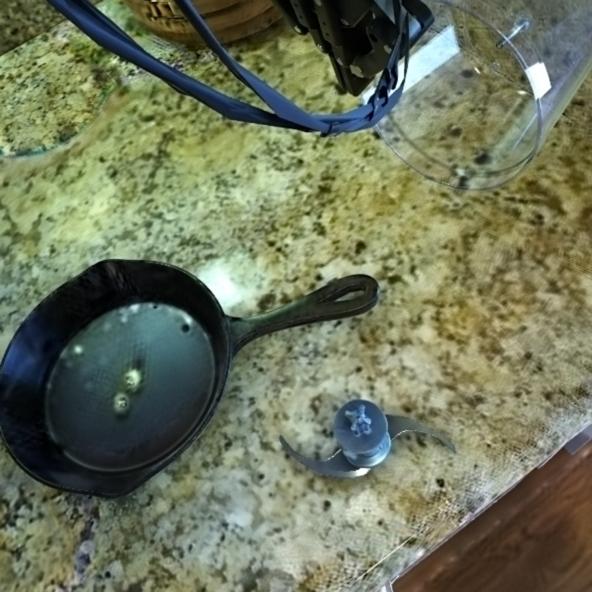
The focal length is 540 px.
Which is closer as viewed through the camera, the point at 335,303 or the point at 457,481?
the point at 457,481

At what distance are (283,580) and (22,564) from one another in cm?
16.0

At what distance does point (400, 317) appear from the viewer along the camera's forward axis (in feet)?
1.191

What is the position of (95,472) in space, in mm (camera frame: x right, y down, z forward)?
(-126, 111, 340)

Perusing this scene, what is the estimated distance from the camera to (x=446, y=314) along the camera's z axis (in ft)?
1.176

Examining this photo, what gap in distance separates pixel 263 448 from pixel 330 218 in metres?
0.178

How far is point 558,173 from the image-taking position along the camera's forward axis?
39.8 centimetres

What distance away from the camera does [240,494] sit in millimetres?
324

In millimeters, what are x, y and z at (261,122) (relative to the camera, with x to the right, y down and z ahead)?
(-10, -49, 153)

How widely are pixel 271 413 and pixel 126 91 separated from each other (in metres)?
0.365

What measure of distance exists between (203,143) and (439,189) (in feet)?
0.686

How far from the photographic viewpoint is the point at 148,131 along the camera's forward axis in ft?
1.626

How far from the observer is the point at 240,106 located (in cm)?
14.6

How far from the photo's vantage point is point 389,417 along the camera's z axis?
1.059 ft

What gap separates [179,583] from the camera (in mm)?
306

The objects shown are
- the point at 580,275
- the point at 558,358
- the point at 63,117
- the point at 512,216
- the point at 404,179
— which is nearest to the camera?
the point at 558,358

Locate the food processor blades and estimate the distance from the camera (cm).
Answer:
(357, 425), 25.7 cm

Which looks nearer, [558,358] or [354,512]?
[354,512]

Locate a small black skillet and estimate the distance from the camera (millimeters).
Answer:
[153, 324], 387 millimeters
